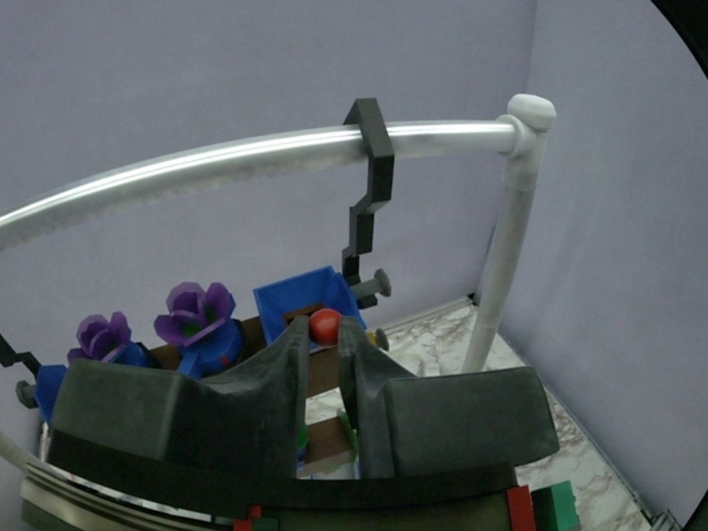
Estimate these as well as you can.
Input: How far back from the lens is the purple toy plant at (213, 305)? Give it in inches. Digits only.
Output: 6.8
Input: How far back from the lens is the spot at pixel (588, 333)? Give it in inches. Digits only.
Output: 21.0
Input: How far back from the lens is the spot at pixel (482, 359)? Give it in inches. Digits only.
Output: 12.4
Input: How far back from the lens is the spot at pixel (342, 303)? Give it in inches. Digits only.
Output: 8.1
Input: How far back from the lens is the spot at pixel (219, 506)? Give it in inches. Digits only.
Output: 1.0
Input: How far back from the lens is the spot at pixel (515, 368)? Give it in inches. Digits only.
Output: 1.5
